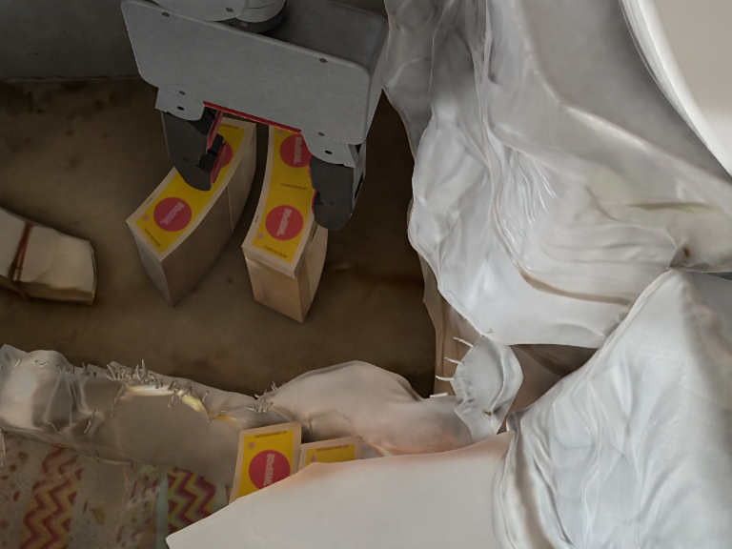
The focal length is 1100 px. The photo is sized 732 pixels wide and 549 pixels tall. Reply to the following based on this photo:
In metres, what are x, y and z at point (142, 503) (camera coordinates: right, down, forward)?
(-0.219, 0.225, 1.077)

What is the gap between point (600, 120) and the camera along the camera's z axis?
63.9 cm

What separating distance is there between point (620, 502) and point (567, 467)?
10.7 centimetres

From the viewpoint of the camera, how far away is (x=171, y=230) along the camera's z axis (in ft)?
3.511

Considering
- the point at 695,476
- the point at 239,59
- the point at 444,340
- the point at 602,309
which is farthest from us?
the point at 444,340

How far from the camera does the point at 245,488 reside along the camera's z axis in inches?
38.12

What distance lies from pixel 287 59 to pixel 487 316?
0.248 meters

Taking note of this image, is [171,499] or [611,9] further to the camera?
[171,499]

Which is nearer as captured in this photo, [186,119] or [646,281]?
[646,281]

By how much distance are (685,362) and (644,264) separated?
0.096 m

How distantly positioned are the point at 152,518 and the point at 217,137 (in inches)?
15.01

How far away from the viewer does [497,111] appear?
65.6cm

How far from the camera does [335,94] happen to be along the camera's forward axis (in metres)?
0.757

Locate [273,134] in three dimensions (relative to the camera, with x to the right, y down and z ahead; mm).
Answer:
(-92, -138, 1087)

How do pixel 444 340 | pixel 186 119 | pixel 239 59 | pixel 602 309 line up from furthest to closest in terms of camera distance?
pixel 444 340, pixel 186 119, pixel 602 309, pixel 239 59

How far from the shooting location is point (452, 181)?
2.812ft

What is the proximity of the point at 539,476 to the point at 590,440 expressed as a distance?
0.199 ft

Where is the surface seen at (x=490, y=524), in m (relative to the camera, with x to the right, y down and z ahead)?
(0.101, 0.203, 0.891)

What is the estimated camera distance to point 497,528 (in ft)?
2.895

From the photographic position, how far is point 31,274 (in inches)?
43.30

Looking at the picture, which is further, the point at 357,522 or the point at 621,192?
the point at 357,522

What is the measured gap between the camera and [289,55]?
0.727 m

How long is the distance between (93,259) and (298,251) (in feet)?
0.766
